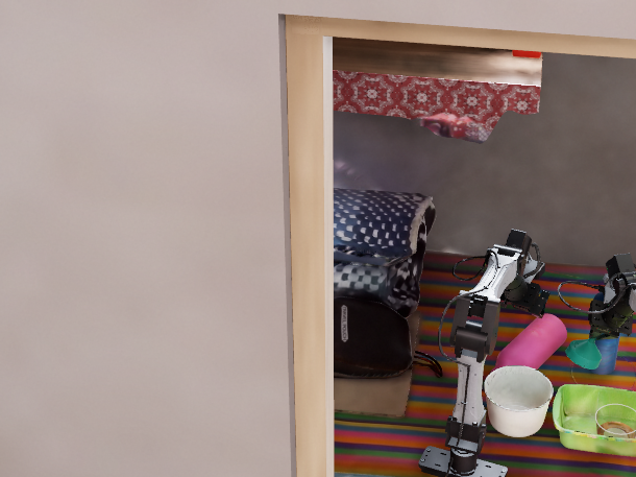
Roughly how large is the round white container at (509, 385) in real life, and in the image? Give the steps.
Real size ~ 18.1 cm
Edges: (518, 365), (518, 437)
Apparent size = 437 - 365 = 72 px
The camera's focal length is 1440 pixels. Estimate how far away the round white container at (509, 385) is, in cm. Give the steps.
Depth = focal length * real size / apparent size = 1440 * 18.1 / 72 = 362.0 cm
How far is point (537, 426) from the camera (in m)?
3.43
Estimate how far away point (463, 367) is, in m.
3.14
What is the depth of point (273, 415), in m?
2.01
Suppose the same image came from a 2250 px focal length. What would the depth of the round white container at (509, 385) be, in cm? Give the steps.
Depth = focal length * real size / apparent size = 2250 * 18.1 / 72 = 565.6 cm
